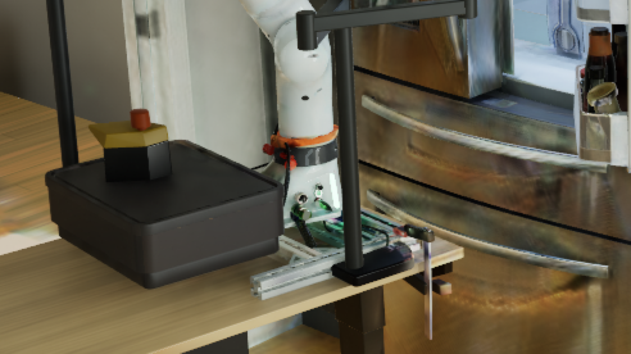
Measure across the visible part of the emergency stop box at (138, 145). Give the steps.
Actual span ≈ 12.8 cm
Edge pixels: (103, 157), (167, 136)
Apparent span = √((167 - 103)² + (157 - 136)²) = 67 px
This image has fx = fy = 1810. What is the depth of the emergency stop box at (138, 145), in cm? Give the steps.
Depth = focal length · actual span / apparent span = 1810 · 12.8 / 67 = 345.8 cm
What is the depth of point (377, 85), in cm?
423.6
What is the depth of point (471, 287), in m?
4.15
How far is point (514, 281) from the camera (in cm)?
404.8
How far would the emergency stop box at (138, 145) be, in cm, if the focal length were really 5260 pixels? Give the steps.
Depth = focal length · actual span / apparent span = 5260 · 12.8 / 67 = 1004.9 cm
